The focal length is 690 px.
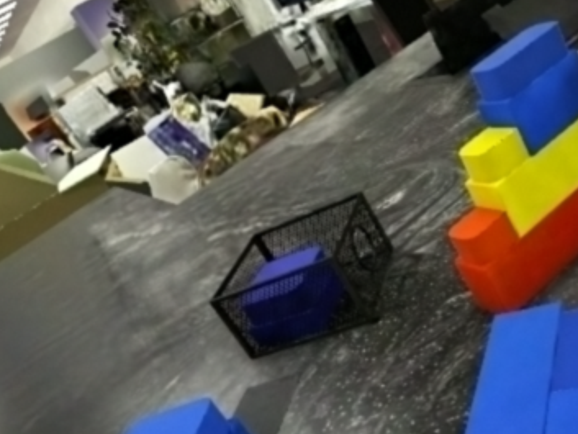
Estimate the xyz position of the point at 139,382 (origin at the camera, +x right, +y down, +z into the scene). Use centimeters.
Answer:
(-12.7, 14.4, 62.0)

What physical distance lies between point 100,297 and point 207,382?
397 millimetres

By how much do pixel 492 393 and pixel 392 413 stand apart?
0.09 meters

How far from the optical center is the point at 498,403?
300 millimetres

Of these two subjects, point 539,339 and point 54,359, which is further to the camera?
point 54,359

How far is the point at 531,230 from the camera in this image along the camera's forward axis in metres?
0.40

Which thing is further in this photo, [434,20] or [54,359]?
[434,20]

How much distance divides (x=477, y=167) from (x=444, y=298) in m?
0.11

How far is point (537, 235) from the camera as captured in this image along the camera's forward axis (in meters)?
0.40

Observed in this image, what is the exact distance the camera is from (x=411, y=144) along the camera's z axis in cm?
77.6

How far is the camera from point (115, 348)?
2.379 feet

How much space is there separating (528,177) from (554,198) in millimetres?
26

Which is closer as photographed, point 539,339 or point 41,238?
point 539,339

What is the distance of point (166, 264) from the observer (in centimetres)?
88.1

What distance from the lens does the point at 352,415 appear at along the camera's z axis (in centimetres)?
41.0

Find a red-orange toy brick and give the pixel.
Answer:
(541, 256)

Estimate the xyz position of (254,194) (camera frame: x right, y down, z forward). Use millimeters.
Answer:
(-44, -31, 945)

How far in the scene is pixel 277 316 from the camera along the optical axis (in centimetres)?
51.0
